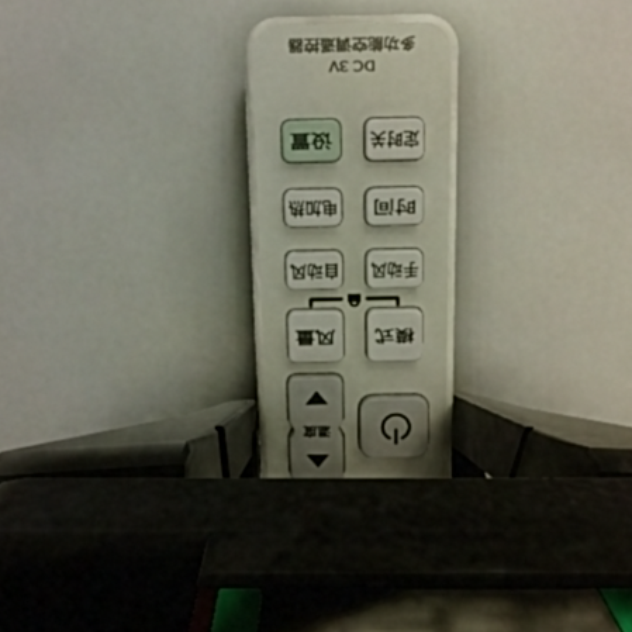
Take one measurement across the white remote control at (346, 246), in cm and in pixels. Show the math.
Actual span ≈ 3.5 cm
Edge pixels: (251, 246), (454, 246)
Apparent span = 454 - 251 = 203 px
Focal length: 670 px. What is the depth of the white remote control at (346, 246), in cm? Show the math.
Depth = focal length · actual span / apparent span = 670 · 3.5 / 203 = 11.6 cm
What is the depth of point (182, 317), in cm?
14.3
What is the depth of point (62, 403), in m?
0.146
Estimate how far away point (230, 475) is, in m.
0.093
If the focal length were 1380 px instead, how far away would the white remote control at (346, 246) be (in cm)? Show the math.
Depth = focal length · actual span / apparent span = 1380 · 3.5 / 203 = 23.8 cm
